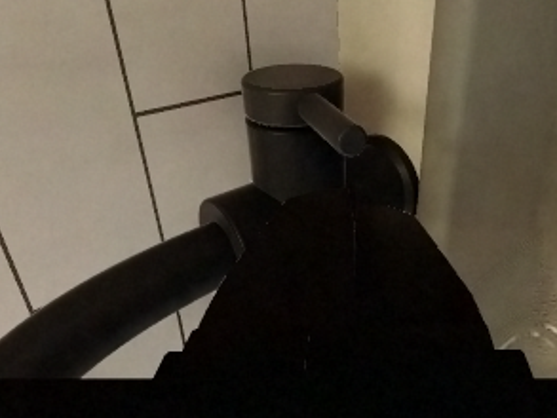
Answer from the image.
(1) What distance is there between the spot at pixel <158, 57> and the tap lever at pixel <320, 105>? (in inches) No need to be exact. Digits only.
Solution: 2
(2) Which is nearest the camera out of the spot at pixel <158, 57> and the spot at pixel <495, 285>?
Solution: spot at pixel <158, 57>
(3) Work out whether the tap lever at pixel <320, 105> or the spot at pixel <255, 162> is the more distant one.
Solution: spot at pixel <255, 162>
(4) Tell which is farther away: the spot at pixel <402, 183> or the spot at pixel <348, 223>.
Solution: spot at pixel <402, 183>
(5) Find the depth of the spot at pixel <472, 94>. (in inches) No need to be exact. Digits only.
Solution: 5
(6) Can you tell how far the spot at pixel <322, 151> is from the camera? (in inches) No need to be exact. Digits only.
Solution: 5
